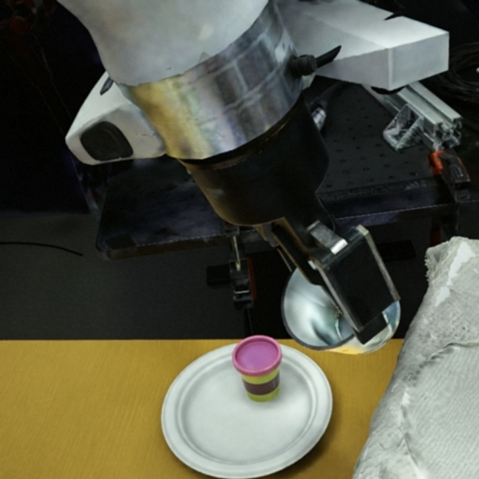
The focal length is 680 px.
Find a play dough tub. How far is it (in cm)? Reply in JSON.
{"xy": [261, 386], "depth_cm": 68.6}
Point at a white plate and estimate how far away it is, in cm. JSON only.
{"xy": [196, 426], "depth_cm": 69.1}
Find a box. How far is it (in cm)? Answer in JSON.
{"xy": [464, 248], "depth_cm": 61.6}
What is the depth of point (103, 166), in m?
2.222
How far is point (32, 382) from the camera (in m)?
0.764
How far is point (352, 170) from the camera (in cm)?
83.4
